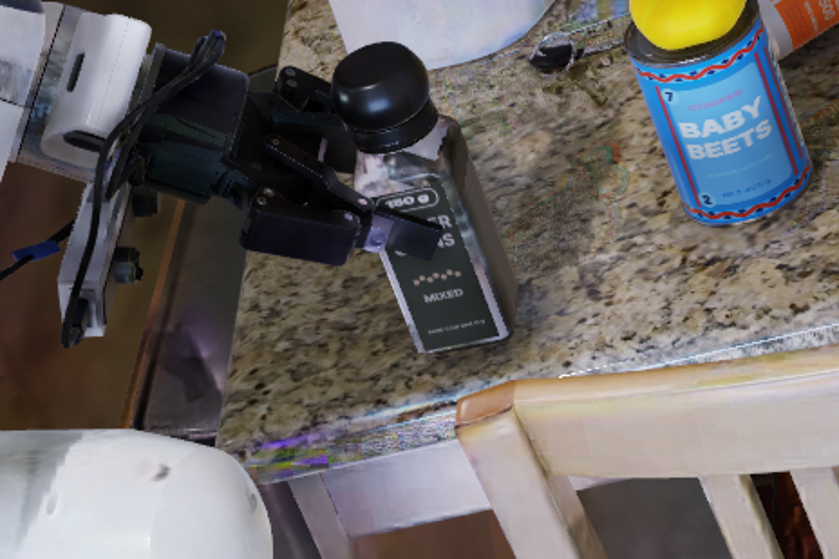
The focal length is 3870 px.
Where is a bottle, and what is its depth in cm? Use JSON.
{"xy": [440, 181], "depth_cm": 202.0}
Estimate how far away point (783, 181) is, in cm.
210.0
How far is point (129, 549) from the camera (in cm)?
167.7
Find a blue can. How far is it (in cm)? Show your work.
Pixel: (745, 123)
Edge pixels: (658, 134), (786, 90)
Size in pixels = sqrt((786 - 658)**2 + (134 - 90)**2) = 135 px
Actual size ~ 7.3 cm
Distance = focal length * actual size / size in pixels = 3870 * 7.3 / 135 = 209.3 cm
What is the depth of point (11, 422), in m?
4.008
